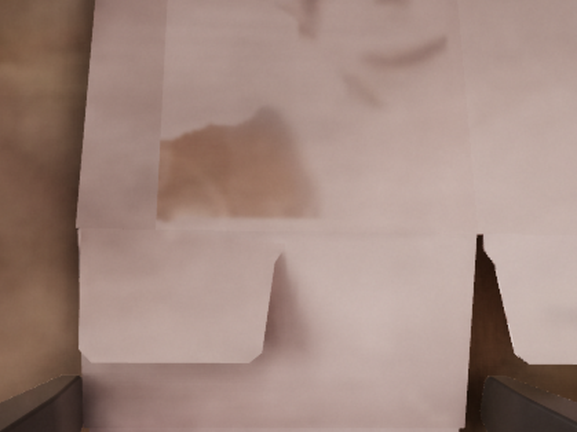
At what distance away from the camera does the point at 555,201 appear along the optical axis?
109 millimetres

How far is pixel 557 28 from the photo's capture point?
122 mm

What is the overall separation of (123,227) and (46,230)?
0.98 inches

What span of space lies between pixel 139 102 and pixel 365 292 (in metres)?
0.062

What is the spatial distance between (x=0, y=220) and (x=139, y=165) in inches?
1.46

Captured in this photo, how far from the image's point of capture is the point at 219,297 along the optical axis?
0.097m

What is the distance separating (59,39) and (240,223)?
2.54 inches

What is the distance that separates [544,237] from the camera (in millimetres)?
106

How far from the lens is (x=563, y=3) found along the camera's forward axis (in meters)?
0.124

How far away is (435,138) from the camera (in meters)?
0.110

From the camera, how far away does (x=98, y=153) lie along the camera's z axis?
0.103m

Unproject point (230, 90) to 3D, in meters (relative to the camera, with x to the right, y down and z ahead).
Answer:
(-0.013, -0.027, 0.110)

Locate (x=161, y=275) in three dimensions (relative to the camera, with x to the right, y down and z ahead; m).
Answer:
(-0.025, 0.012, 0.097)

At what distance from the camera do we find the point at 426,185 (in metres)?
0.107

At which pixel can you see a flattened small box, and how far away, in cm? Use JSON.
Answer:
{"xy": [265, 271], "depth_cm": 10.0}
